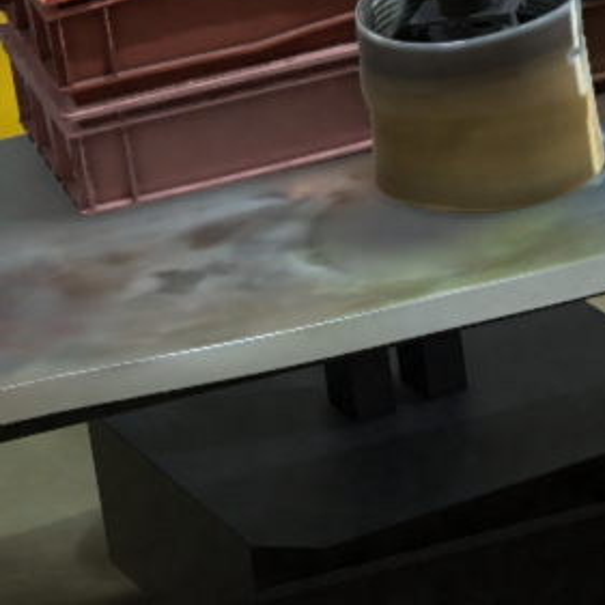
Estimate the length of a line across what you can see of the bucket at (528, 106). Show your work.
Actual size ≈ 21.7 cm
Opposite edges: (366, 103), (589, 75)
Apparent size = √((589 − 366)² + (103 − 75)²) = 225 px
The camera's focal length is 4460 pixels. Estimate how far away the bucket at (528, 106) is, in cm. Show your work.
Distance from the camera = focal length × actual size ÷ apparent size = 4460 × 21.7 ÷ 225 = 430.1 cm
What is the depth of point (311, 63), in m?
4.396
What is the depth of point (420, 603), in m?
4.962
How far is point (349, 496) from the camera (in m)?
4.999
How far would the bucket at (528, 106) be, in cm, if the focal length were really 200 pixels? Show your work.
Distance from the camera = focal length × actual size ÷ apparent size = 200 × 21.7 ÷ 225 = 19.3 cm
